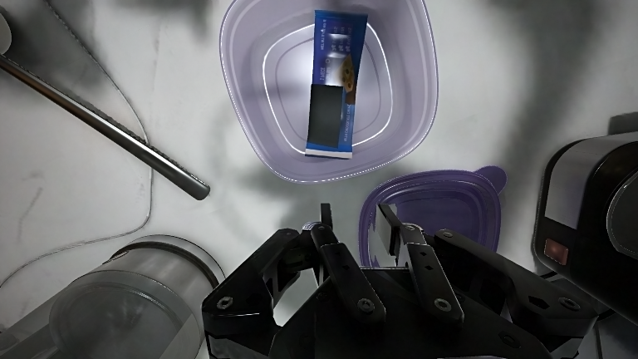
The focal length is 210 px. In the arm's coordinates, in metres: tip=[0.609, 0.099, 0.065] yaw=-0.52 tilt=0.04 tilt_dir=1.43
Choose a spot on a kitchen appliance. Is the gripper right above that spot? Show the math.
Kitchen appliance: at (576, 192)
Going straight down, the gripper lands at: (342, 182)
Error right in the image ≈ 0.230 m
Error up in the image ≈ 0.004 m
Image right, in the arm's axes = (cos(yaw), sin(yaw)) = (cos(-0.52), sin(-0.52)) = (0.868, -0.497)
Image up, in the arm's axes = (-sin(yaw), cos(yaw)) = (0.497, 0.868)
Move = error right × image right + error up × image up = 0.230 × (0.868, -0.497) + 0.004 × (0.497, 0.868) = (0.202, -0.111) m
New position = tip + move = (0.609, 0.099) + (0.202, -0.111) = (0.811, -0.012) m
Length of the move = √(0.202² + (-0.111)²) = 0.230 m
Lined up (within 0.02 m)? 0.230 ≥ 0.02, so no
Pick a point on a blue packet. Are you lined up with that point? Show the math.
Blue packet: at (336, 66)
Going straight down, the gripper lands at: (342, 182)
Error right in the image ≈ -0.013 m
Error up in the image ≈ 0.121 m
Image right, in the arm's axes = (cos(yaw), sin(yaw)) = (cos(-0.52), sin(-0.52)) = (0.868, -0.497)
Image up, in the arm's axes = (-sin(yaw), cos(yaw)) = (0.497, 0.868)
Move = error right × image right + error up × image up = -0.013 × (0.868, -0.497) + 0.121 × (0.497, 0.868) = (0.049, 0.111) m
New position = tip + move = (0.609, 0.099) + (0.049, 0.111) = (0.658, 0.210) m
Length of the move = √(0.049² + 0.111²) = 0.121 m
Lined up (within 0.02 m)? 0.121 ≥ 0.02, so no
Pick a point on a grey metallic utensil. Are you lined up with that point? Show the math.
Grey metallic utensil: at (89, 119)
Going straight down, the gripper lands at: (342, 182)
Error right in the image ≈ -0.261 m
Error up in the image ≈ 0.069 m
Image right, in the arm's axes = (cos(yaw), sin(yaw)) = (cos(-0.52), sin(-0.52)) = (0.868, -0.497)
Image up, in the arm's axes = (-sin(yaw), cos(yaw)) = (0.497, 0.868)
Move = error right × image right + error up × image up = -0.261 × (0.868, -0.497) + 0.069 × (0.497, 0.868) = (-0.192, 0.190) m
New position = tip + move = (0.609, 0.099) + (-0.192, 0.190) = (0.417, 0.289) m
Length of the move = √((-0.192)² + 0.190²) = 0.270 m
Lined up (within 0.02 m)? 0.270 ≥ 0.02, so no
